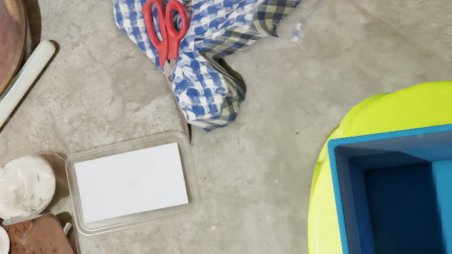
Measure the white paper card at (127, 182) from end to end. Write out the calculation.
Actual size ~ 15.9 cm
Opposite edges: (79, 192), (182, 172)
Size in the image = sqrt((182 - 79)**2 + (192 - 172)**2) = 105 px
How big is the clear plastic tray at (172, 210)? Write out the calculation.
Actual size ~ 19.3 cm
Opposite edges: (70, 196), (194, 170)
Size in the image = sqrt((194 - 70)**2 + (196 - 170)**2) = 127 px
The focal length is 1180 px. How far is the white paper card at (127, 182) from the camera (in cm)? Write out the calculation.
Distance from the camera = focal length * actual size / size in the image = 1180 * 15.9 / 105 = 178.7 cm
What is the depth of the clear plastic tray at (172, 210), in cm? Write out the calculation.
Distance from the camera = focal length * actual size / size in the image = 1180 * 19.3 / 127 = 179.3 cm
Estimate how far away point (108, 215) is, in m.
1.751
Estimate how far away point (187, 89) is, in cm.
171.0
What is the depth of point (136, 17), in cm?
179.7
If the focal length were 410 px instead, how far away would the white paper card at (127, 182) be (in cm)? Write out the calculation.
Distance from the camera = focal length * actual size / size in the image = 410 * 15.9 / 105 = 62.1 cm
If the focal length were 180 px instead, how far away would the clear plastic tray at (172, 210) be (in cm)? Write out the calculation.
Distance from the camera = focal length * actual size / size in the image = 180 * 19.3 / 127 = 27.4 cm
